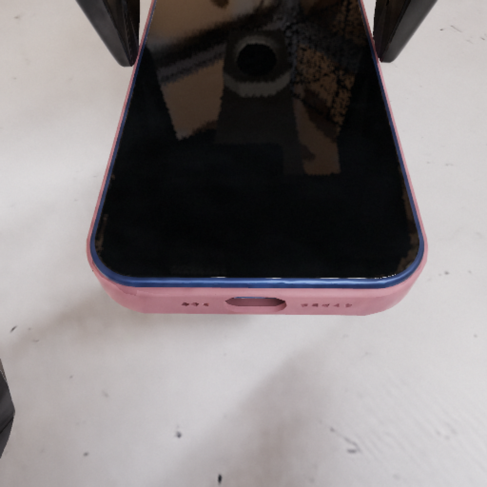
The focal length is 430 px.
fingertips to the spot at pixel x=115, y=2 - Left by 4 centimeters; up by 7 centimeters; forward by 7 centimeters.
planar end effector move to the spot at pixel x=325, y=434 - Right by 3 centimeters; down by 6 centimeters.
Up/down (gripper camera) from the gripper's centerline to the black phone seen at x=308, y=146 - Up.
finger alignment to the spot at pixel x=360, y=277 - Right by 2 centimeters; up by 2 centimeters.
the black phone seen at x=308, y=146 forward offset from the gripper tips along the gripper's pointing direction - 5 centimeters.
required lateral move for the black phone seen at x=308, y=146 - Right.
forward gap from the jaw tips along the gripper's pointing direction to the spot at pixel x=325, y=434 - 4 centimeters.
